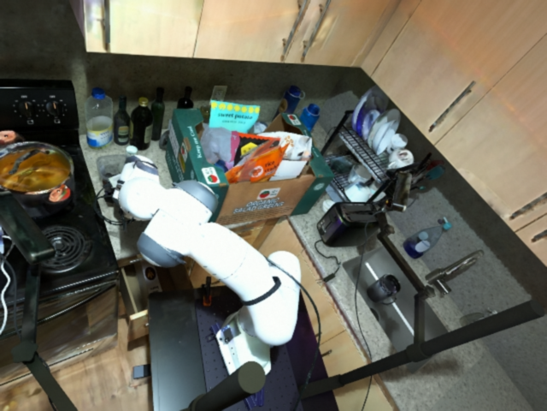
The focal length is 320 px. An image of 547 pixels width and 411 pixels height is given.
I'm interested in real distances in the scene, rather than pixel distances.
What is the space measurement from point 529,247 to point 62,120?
165.8 cm

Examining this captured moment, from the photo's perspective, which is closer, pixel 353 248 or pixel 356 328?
pixel 356 328

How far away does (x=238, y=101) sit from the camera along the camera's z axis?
66.72 inches

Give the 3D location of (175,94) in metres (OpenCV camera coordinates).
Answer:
(-0.444, -0.502, 1.471)

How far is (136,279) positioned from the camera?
154.7 cm

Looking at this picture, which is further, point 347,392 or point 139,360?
point 139,360

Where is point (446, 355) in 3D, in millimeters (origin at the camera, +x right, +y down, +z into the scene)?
(763, 661, 1429)

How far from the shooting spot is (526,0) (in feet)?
3.131

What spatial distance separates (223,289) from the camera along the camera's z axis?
1.237m

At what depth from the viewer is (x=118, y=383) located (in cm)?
165.6

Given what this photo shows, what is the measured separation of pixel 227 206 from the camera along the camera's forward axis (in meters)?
1.278

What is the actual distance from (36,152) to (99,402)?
1.267m

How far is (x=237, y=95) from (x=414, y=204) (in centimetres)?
108.2

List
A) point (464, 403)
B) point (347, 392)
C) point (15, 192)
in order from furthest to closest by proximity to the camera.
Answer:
1. point (347, 392)
2. point (464, 403)
3. point (15, 192)

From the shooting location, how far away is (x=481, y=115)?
3.638 ft

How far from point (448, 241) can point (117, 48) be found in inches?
62.78

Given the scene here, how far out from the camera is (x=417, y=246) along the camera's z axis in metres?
1.664
